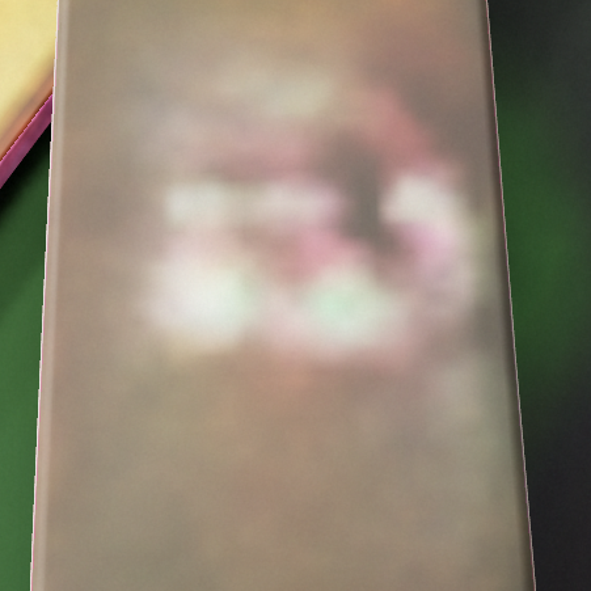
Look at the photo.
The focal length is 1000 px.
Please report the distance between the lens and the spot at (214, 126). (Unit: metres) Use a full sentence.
In camera coordinates, the spot at (214, 126) has a depth of 0.114 meters.

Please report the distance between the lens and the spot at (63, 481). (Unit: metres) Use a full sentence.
In camera coordinates, the spot at (63, 481) has a depth of 0.103 meters.

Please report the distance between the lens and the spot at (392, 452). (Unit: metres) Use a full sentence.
In camera coordinates, the spot at (392, 452) has a depth of 0.104 meters.

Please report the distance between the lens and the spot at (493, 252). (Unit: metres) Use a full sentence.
In camera coordinates, the spot at (493, 252) has a depth of 0.110 meters.

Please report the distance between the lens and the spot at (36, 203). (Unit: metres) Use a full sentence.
In camera coordinates, the spot at (36, 203) has a depth of 0.164 meters.

